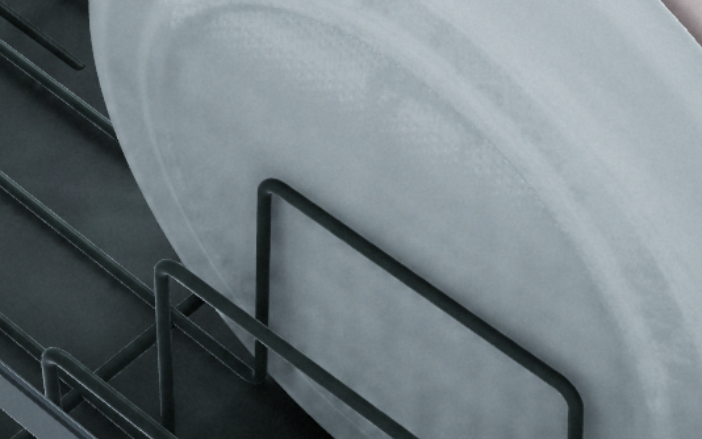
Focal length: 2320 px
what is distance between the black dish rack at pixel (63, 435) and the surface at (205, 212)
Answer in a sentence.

The distance of the black dish rack at pixel (63, 435) from the surface at (205, 212) is about 10.2 centimeters.

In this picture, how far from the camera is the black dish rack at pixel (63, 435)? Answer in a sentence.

From where the picture was taken, the black dish rack at pixel (63, 435) is about 39.2 centimeters away.

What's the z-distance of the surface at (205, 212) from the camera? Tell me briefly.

The depth of the surface at (205, 212) is 48.4 centimeters.

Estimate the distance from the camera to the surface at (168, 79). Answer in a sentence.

The camera sees the surface at (168, 79) at a depth of 45.7 centimeters.

